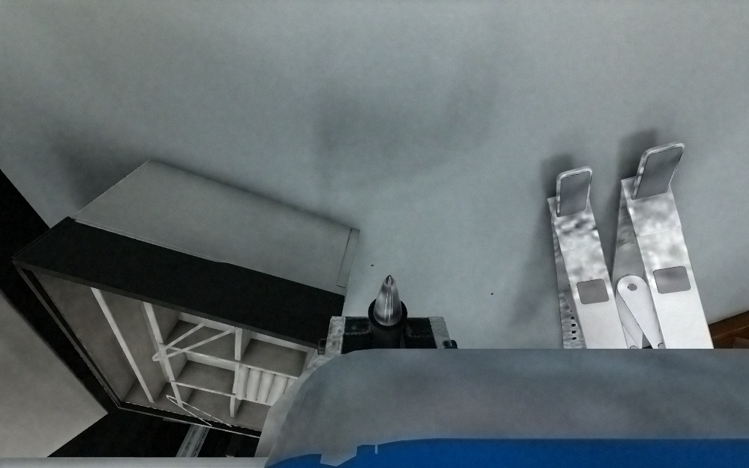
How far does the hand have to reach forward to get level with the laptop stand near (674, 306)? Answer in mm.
70 mm
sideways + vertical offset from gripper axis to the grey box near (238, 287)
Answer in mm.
Left by 88 mm and down by 36 mm
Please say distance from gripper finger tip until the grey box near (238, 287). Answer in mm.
115 mm
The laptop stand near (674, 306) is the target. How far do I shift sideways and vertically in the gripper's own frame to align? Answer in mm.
Right by 193 mm and down by 56 mm
